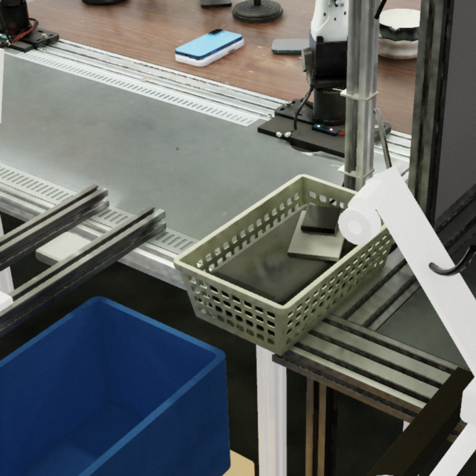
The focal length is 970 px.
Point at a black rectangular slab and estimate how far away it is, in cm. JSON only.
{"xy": [328, 224], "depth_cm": 123.7}
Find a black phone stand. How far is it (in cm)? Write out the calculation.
Position in the image: (263, 13)
Endpoints: (231, 11), (283, 11)
Size in the image = 283 - 231 = 52 px
Physical size ≈ 11.4 cm
Distance from the camera = focal length * physical size / size in the image = 970 * 11.4 / 52 = 212.7 cm
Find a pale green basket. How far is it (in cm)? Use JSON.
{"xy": [273, 202], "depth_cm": 129.2}
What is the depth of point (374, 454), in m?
2.054
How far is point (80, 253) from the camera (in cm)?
128.9
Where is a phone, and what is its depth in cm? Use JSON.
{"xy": [205, 46], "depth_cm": 194.3}
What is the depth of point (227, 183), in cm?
150.3
